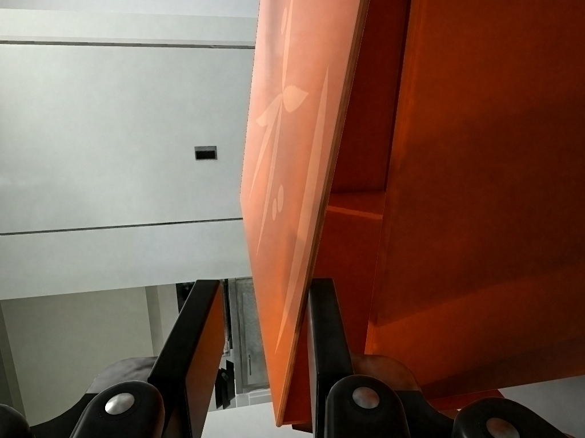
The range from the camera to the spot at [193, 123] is 166.1 cm.
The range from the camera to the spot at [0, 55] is 146.5 cm.
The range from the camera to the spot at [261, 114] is 20.0 cm.
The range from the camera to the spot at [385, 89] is 28.0 cm.
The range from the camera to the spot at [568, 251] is 10.6 cm.
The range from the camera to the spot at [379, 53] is 26.8 cm.
